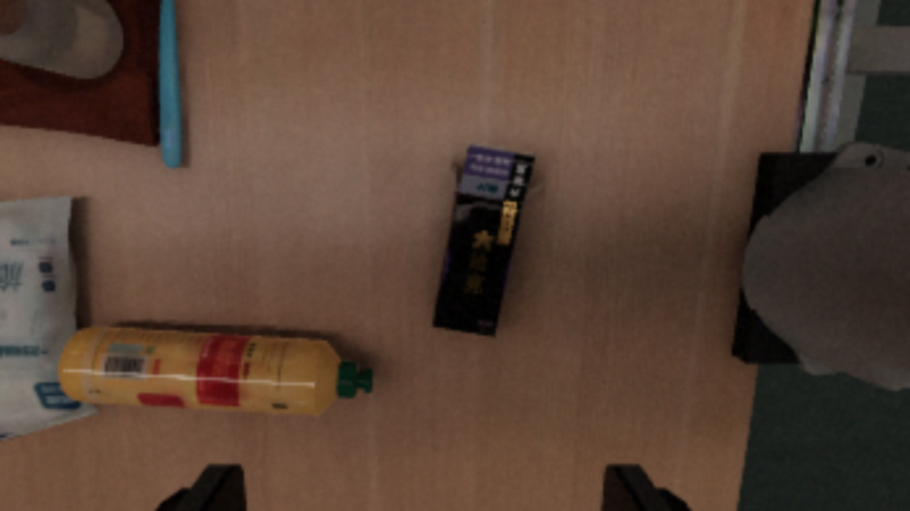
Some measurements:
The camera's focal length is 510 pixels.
Could you work out the distance between the whitish-grey bottle @ [66, 22] and the black box @ [465, 268] (inches)?
12.0
Give the depth of the whitish-grey bottle @ [66, 22] relative to the camera. [inches]
12.6
Give me the longest visible dimension of the yellow bottle @ [114, 368]. [inches]
8.1
What's the camera's distance to the light blue toothbrush (inches)?
15.2
1 in of clearance, enough for the yellow bottle @ [114, 368]?
No.
Estimate how far the light blue toothbrush @ [169, 103] lies from the yellow bottle @ [114, 368] in the physical scene. [inches]
7.9
